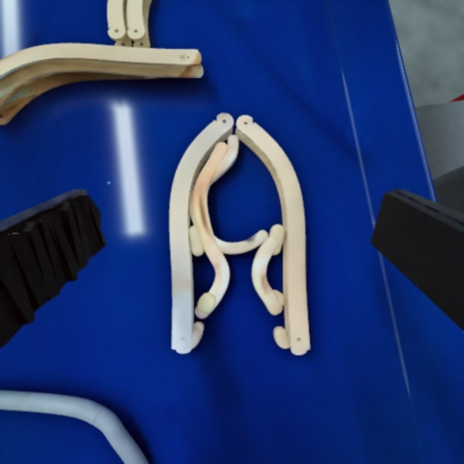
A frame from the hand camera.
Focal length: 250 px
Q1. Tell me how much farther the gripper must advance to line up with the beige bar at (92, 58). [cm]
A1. Still 8.0 centimeters.

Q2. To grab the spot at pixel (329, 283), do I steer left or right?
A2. The answer is right.

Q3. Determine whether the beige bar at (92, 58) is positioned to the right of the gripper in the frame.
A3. No.

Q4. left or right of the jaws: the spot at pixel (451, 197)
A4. Easy: right.

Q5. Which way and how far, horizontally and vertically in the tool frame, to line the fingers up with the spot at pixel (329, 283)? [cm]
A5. Move the gripper 5.1 centimeters to the right and 5.1 centimeters down.

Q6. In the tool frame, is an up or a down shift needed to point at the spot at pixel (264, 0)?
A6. In the gripper's own frame, the vertical direction toward the spot at pixel (264, 0) is up.

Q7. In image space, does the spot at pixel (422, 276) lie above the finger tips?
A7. No.

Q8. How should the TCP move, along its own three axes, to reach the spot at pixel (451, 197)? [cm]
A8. In the end effector's own frame, reaching the spot at pixel (451, 197) takes a move of 28.6 centimeters to the right, 6.6 centimeters down and 23.4 centimeters forward.

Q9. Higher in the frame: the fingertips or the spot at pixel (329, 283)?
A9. The fingertips are higher in the frame.

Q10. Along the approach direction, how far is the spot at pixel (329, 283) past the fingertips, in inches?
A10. Approx. 1.2 inches.

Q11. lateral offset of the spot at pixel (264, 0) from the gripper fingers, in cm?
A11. Something like 1.8 centimeters to the right.

